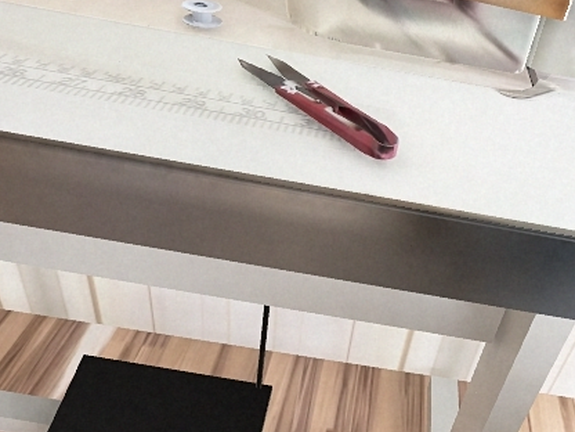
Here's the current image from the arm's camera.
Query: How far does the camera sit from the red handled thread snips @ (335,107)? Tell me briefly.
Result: 9.8 inches, roughly.
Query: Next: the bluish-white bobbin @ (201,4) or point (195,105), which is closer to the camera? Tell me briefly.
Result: Closer: point (195,105)
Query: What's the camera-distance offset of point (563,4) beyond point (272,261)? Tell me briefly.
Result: 1.5 inches, approximately.
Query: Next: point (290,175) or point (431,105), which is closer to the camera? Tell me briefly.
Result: The nearer one is point (290,175).
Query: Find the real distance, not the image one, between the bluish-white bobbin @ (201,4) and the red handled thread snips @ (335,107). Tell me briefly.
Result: Close to 4.8 inches.
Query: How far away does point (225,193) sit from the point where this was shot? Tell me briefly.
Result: Approximately 8.4 inches.
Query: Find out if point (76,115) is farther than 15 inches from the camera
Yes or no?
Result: No.
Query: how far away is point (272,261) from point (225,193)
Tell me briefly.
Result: That's roughly 1.3 inches.
